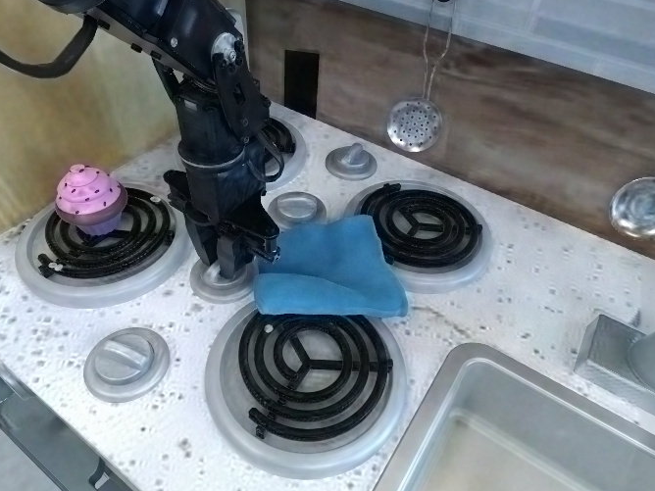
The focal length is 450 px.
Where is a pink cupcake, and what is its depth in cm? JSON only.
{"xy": [90, 205], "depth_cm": 32.7}
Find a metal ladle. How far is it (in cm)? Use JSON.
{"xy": [647, 216], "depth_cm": 36.8}
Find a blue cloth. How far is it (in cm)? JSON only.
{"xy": [335, 255], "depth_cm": 36.5}
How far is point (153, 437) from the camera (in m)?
0.271
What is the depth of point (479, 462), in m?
0.337
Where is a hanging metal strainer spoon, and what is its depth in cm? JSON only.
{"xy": [397, 107], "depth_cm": 43.6}
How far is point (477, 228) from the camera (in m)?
0.386
